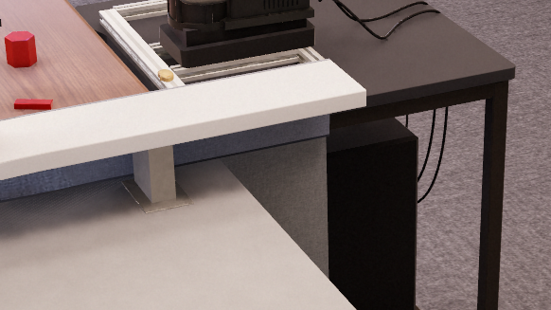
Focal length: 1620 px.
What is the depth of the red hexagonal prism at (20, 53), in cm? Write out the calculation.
Actual span ~ 5.1 cm
Opposite edges: (18, 31), (22, 67)
Span in the image = sqrt((22 - 18)**2 + (67 - 31)**2) = 36 px
Depth = focal length * actual span / span in the image = 1620 * 5.1 / 36 = 229.5 cm
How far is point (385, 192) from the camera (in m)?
2.574
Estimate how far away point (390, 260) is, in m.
2.640
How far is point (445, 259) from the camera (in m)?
3.228
